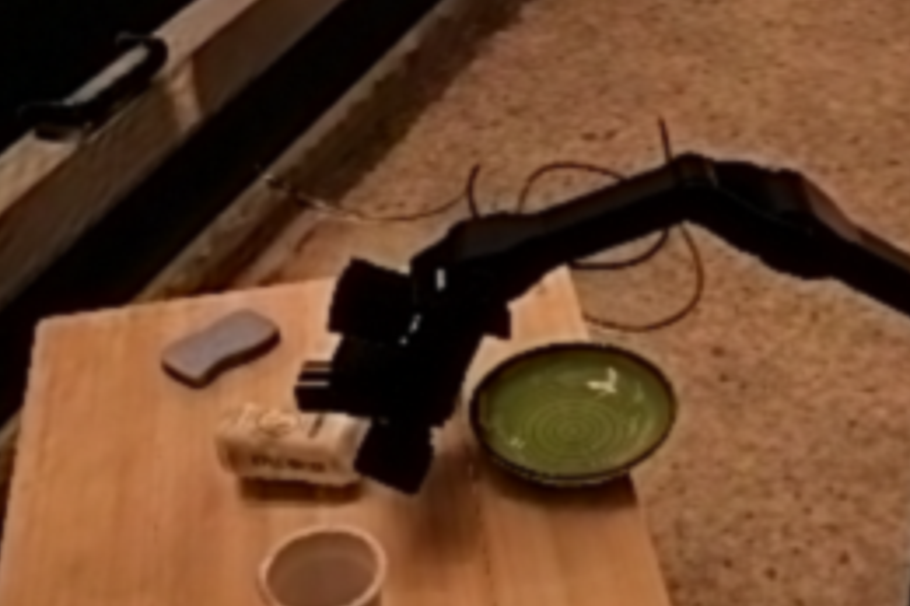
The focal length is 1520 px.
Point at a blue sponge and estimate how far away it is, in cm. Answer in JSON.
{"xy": [232, 341], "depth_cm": 161.3}
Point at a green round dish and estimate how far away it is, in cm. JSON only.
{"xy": [617, 390], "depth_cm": 150.1}
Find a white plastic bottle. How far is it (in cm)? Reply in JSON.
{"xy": [264, 453], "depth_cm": 141.9}
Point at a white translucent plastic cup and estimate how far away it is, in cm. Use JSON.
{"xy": [320, 565], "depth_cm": 125.3}
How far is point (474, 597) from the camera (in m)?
1.331
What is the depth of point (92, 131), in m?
2.020
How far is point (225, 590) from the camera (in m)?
1.366
